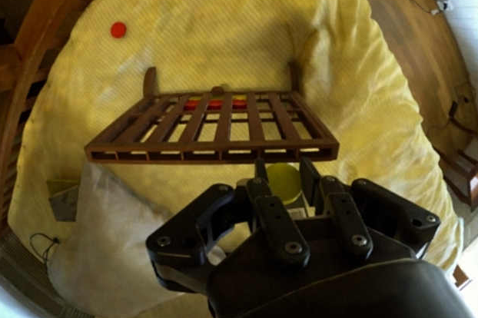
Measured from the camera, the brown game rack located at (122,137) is 225 mm away.
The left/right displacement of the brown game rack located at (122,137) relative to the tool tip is 157 mm left.
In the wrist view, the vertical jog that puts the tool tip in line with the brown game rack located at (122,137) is 7 mm up.
